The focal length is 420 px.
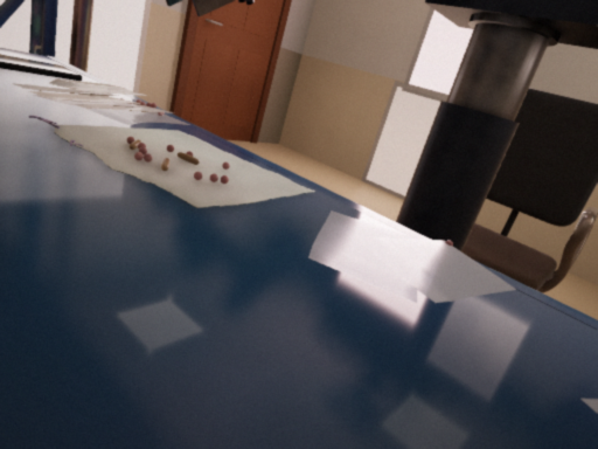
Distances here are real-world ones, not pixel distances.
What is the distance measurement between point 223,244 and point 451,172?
703 millimetres

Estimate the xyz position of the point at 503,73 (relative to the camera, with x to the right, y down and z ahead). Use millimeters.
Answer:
(373, -275, 768)

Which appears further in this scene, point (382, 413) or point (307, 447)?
point (382, 413)

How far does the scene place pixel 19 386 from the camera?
0.110 meters

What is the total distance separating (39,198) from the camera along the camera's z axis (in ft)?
0.703

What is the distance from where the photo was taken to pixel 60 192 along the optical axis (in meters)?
0.228

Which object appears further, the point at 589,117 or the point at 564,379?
the point at 589,117

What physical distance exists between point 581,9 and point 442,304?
2.232ft

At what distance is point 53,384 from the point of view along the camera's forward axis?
0.114m

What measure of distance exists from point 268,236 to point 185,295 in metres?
0.087

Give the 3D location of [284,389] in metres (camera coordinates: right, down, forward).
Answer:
(-0.005, 0.053, 0.135)

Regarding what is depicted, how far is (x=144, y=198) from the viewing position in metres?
0.252

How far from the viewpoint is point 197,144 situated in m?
0.412

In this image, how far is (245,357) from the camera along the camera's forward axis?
145mm

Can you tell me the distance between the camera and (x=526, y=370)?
0.617 feet

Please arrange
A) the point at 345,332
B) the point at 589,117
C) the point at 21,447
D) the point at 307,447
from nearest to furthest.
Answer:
the point at 21,447 → the point at 307,447 → the point at 345,332 → the point at 589,117

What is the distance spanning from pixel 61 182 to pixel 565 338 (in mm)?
294
